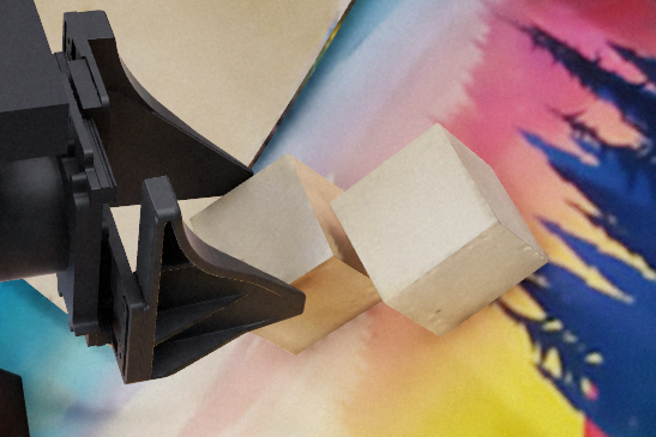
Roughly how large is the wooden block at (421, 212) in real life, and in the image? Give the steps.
True span: about 8.0 cm
Opposite edges: (385, 161), (487, 305)
Span in the image = sqrt((487 - 385)^2 + (305 - 161)^2) = 176 px
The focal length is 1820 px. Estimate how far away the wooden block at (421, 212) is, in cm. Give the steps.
Distance = focal length * true span / span in the image = 1820 * 8.0 / 176 = 82.7 cm
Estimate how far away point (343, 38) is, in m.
0.902
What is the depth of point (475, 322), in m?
0.815
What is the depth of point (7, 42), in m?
0.665
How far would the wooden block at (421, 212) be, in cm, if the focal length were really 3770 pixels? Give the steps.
Distance = focal length * true span / span in the image = 3770 * 8.0 / 176 = 171.4 cm
